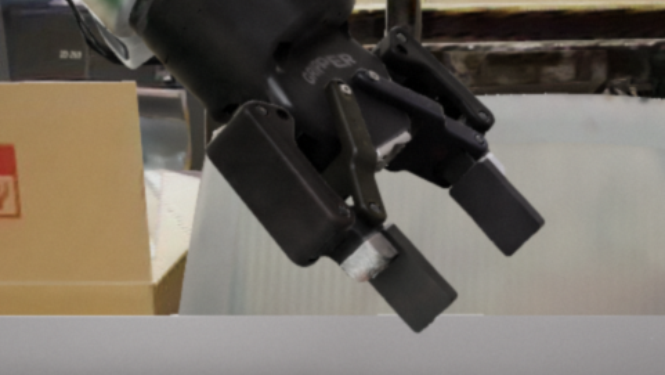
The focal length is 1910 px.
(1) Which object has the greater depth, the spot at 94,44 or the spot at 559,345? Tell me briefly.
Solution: Probably the spot at 559,345.
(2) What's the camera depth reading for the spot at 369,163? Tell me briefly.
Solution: It's roughly 71.1cm from the lens.
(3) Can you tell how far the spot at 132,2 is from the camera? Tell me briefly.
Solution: 73.8cm.
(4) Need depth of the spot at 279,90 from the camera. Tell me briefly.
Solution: Roughly 71.7cm from the viewpoint.
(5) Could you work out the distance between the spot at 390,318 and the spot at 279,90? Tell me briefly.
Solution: That's roughly 43.0cm.
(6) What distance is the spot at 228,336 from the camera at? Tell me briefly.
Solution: I'd estimate 110.4cm.
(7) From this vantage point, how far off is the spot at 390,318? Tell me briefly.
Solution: Its depth is about 112.8cm.
